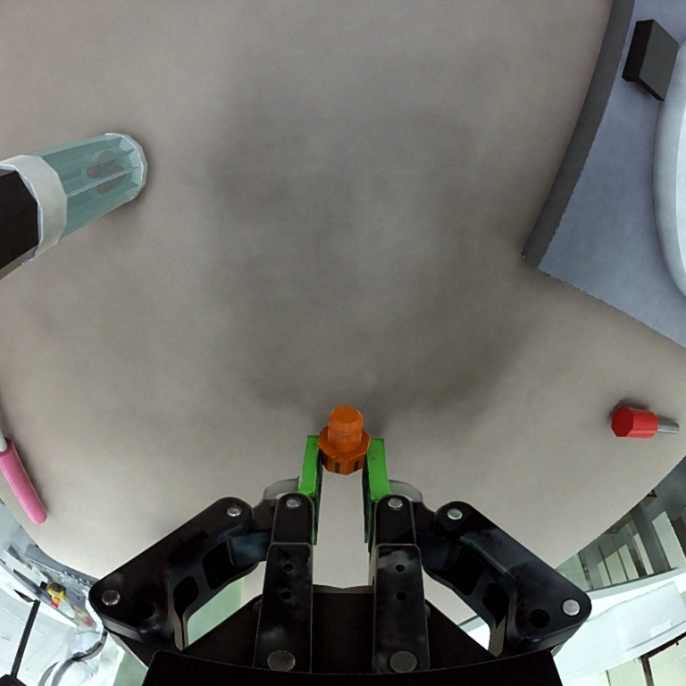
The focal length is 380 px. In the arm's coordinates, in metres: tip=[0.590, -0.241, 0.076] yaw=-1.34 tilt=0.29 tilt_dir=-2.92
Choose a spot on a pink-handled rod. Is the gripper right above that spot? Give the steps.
Pink-handled rod: pixel (2, 447)
Spot straight below the gripper: (342, 424)
Gap right in the image ~ -0.246 m
Gap up in the image ~ -0.044 m
Image right, in the arm's axes = (cos(yaw), sin(yaw)) = (cos(-1.34), sin(-1.34)) = (0.229, -0.973)
Image up, in the arm's axes = (-sin(yaw), cos(yaw)) = (0.973, 0.229)
Move = gap right * image right + gap up * image up = -0.246 * (0.229, -0.973) + (-0.044) * (0.973, 0.229) = (-0.099, 0.229) m
New position = tip + move = (0.590, -0.241) + (-0.099, 0.229) = (0.491, -0.012) m
Length of the move = sqrt((-0.099)**2 + 0.229**2) = 0.249 m
Lined up (within 0.02 m)? 0.249 >= 0.02, so no
